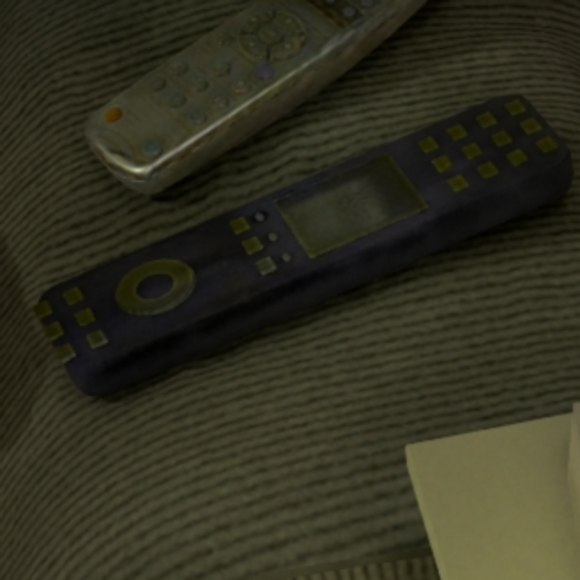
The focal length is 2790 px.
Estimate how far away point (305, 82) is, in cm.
105.8
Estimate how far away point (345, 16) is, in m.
1.067
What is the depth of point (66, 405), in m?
0.993
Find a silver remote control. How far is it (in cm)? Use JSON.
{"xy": [209, 89], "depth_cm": 105.3}
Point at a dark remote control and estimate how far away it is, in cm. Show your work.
Pixel: (365, 214)
Edges: (54, 351), (558, 135)
Size in the image = √((558 − 54)² + (351 − 135)²) = 548 px
Actual size ≈ 19.7 cm
Depth = focal length × actual size / size in the image = 2790 × 19.7 / 548 = 100.3 cm
